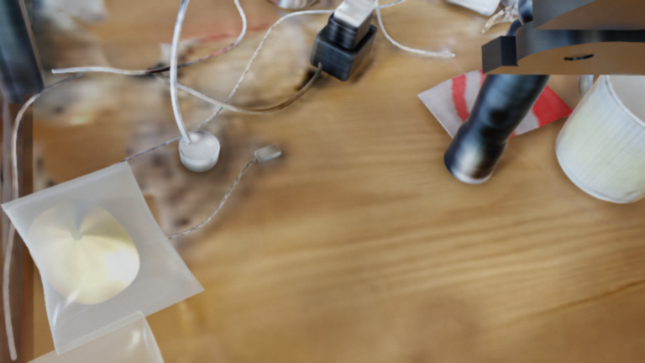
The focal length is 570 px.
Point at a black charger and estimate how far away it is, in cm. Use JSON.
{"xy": [336, 42], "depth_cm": 43.8}
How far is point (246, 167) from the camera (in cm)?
38.9
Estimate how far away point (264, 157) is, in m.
0.395
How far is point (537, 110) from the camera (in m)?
0.470
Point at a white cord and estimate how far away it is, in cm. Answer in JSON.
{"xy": [113, 70], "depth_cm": 39.7}
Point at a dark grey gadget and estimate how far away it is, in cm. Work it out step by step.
Position in the image: (497, 95)
Edges: (472, 107), (513, 132)
Size in pixels = sqrt((513 - 472)^2 + (132 - 107)^2) = 48 px
Actual size ≈ 3.2 cm
Distance = focal length * actual size / size in pixels = 570 * 3.2 / 48 = 38.0 cm
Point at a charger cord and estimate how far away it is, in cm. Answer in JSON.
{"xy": [216, 102], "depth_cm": 41.3}
